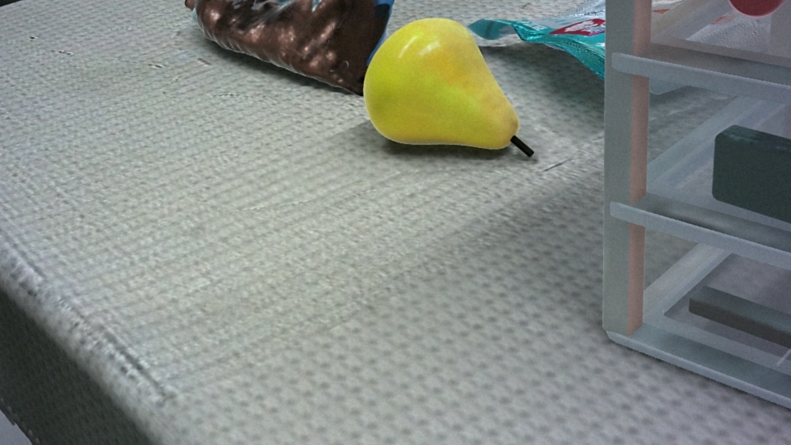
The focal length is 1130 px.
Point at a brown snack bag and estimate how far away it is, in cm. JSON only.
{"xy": [348, 35], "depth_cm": 74.6}
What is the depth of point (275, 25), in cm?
76.8
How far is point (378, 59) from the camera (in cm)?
63.5
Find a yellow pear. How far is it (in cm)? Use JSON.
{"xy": [439, 105], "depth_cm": 62.2}
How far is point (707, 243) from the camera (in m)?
0.42
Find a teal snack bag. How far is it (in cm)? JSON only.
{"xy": [584, 38], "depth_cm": 66.9}
